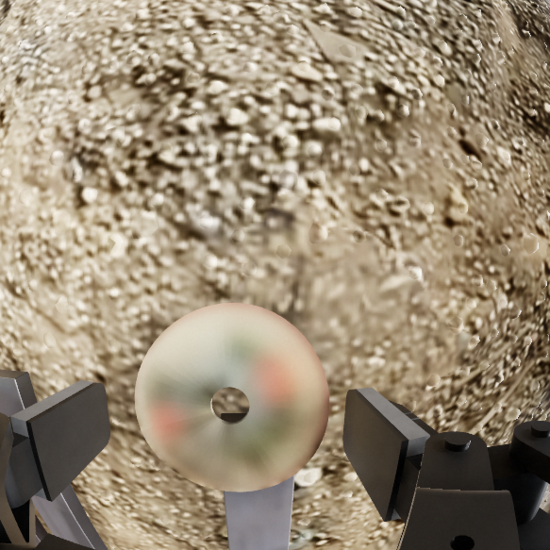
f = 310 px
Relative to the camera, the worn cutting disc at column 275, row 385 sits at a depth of 0.086m.
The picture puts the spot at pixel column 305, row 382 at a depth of 0.087m.
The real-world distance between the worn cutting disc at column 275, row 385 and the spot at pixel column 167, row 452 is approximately 0.040m.
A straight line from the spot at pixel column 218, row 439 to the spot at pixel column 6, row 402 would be 0.084m long.
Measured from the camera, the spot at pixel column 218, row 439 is 0.081m away.
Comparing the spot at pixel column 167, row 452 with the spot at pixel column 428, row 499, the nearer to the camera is the spot at pixel column 428, row 499.
